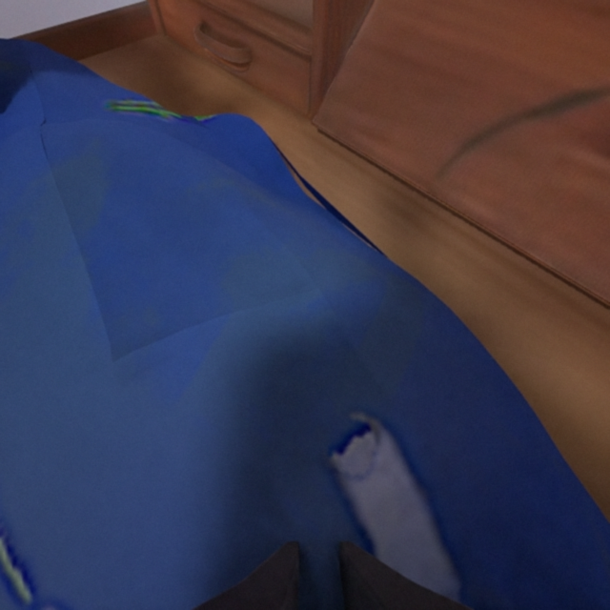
* **the wooden drawer near <260, 56> relative offset (hand frame):** Left by 4.6 cm, up by 32.1 cm, forward by 23.7 cm
